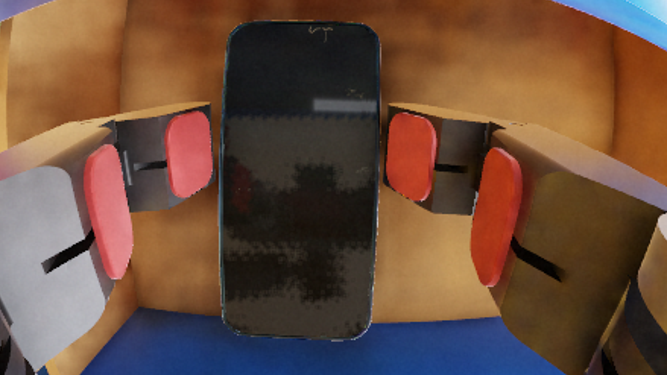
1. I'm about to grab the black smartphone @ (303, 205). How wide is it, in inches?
3.1 inches.
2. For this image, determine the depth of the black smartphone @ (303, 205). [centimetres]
16.5 centimetres.
